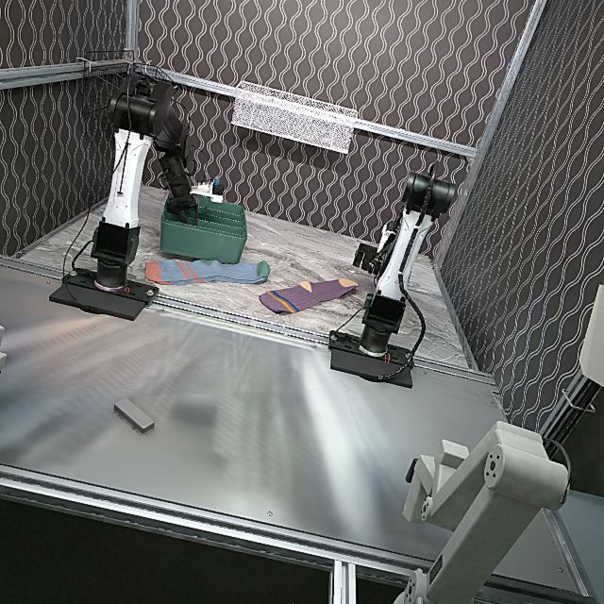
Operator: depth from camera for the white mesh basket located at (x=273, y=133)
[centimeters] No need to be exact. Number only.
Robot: 152
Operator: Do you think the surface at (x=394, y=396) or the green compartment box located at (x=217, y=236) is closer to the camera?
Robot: surface at (x=394, y=396)
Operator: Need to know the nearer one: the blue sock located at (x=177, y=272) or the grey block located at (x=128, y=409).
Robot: grey block
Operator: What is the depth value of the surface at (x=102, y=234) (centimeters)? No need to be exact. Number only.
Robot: 101
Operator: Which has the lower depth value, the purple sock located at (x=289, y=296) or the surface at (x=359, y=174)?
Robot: purple sock located at (x=289, y=296)
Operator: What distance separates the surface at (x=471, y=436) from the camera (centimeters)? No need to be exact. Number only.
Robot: 92
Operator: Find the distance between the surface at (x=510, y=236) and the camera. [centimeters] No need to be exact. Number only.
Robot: 120
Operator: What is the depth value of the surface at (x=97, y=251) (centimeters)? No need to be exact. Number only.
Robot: 104
